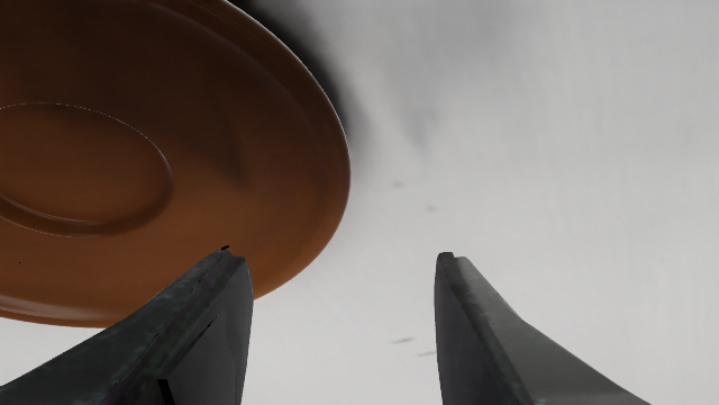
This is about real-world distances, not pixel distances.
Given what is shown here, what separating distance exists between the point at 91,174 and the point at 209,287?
0.056 metres

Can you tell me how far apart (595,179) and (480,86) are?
0.043 metres

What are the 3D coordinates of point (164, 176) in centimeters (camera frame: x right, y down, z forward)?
(-4.1, -0.5, 16.7)

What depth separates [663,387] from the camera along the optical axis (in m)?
0.273

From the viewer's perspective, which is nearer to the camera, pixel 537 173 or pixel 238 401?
pixel 238 401

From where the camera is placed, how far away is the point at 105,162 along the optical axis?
163mm

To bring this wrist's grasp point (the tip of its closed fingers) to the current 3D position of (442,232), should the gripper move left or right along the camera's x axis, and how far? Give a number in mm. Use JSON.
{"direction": "right", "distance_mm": 24}

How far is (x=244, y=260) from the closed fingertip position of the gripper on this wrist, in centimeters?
1.7

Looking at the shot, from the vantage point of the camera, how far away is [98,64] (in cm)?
13.8

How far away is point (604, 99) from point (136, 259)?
4.28 inches

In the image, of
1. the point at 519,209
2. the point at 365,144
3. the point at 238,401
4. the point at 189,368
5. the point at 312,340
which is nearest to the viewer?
the point at 189,368

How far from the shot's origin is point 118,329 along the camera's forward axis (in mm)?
101

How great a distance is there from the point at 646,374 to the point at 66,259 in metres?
0.185

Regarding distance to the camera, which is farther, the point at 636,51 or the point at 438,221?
the point at 438,221

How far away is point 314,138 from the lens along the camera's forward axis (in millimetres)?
152

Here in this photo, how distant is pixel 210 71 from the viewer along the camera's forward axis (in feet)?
0.461

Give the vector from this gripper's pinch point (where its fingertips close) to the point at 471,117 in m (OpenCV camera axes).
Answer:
(0.027, -0.024, 0.020)

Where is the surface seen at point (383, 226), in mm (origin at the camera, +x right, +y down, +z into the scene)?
(6, 6, 190)

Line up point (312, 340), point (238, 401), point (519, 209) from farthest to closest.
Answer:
point (312, 340)
point (519, 209)
point (238, 401)

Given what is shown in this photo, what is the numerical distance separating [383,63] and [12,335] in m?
0.138

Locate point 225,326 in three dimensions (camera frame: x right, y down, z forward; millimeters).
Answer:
(-21, 20, 128)

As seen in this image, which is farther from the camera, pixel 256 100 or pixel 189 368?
pixel 256 100

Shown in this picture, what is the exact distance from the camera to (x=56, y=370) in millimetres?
89

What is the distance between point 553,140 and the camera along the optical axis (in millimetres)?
169

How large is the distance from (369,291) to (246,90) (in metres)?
0.085

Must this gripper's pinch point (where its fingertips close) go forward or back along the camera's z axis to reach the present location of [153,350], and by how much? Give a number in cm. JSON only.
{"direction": "back", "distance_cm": 4.4}

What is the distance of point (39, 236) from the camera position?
0.579 feet
